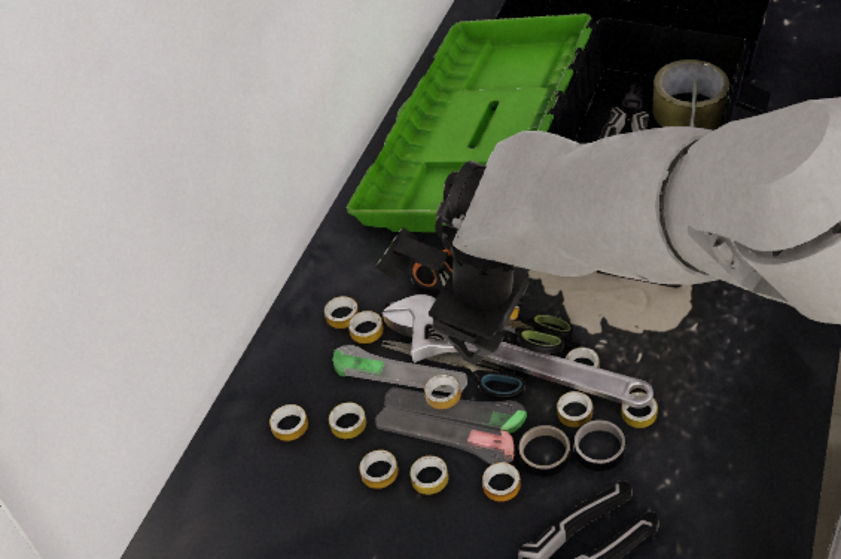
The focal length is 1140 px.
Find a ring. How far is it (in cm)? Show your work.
Pixel: (542, 431)
Endpoints: (517, 451), (571, 451)
Span in the image = 571 - 517 = 54 px
Real span ~ 5.1 cm
Depth = focal length * real span / span in the image = 1140 * 5.1 / 54 = 107.7 cm
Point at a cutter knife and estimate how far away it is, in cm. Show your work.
Pixel: (404, 424)
Endpoints: (375, 417), (503, 449)
Span in the image = sqrt((503 - 375)**2 + (449 - 417)**2) = 132 px
Real span ~ 13.4 cm
Depth = focal length * real span / span in the image = 1140 * 13.4 / 132 = 115.7 cm
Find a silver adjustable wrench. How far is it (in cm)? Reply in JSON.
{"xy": [611, 382], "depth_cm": 113.3}
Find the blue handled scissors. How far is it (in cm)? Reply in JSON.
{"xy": [484, 375], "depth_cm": 115.7}
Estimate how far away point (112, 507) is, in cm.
100.5
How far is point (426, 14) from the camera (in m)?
1.558
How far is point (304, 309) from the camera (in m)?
1.233
